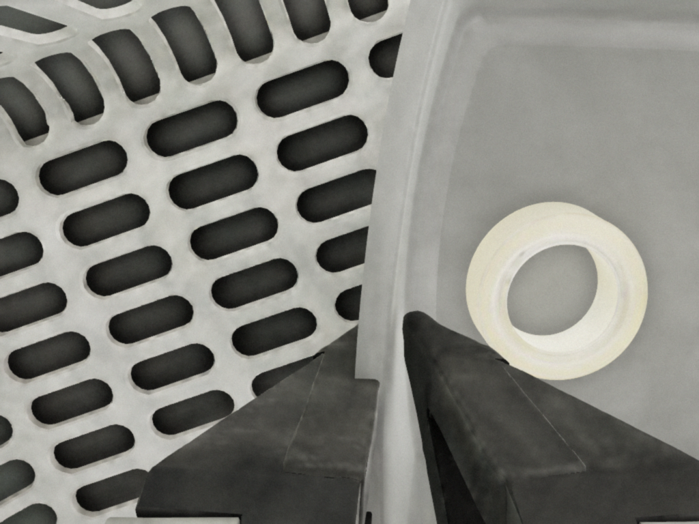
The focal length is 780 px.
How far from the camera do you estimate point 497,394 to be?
11.5 cm

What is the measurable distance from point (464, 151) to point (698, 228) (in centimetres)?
6.4

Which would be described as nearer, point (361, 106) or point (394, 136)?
point (394, 136)

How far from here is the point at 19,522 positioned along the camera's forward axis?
0.225 m

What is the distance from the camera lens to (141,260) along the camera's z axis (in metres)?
0.207

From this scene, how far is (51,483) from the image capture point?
214mm

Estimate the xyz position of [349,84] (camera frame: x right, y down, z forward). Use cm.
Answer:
(0.0, -4.4, 19.1)

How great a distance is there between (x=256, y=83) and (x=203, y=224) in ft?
0.125

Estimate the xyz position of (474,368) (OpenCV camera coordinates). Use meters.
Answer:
(0.021, 0.017, 0.128)

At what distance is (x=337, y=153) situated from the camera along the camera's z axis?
201 mm

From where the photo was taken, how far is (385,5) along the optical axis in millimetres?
193

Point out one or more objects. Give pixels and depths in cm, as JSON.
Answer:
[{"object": "grey shopping basket", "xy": [106, 357], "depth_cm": 20.6}]

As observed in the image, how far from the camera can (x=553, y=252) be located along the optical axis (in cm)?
19.9

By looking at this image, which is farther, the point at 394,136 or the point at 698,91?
the point at 698,91

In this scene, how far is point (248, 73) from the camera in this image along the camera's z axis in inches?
7.46

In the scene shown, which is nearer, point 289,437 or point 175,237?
point 289,437

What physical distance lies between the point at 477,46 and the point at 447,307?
66 millimetres

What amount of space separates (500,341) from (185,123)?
3.79 inches
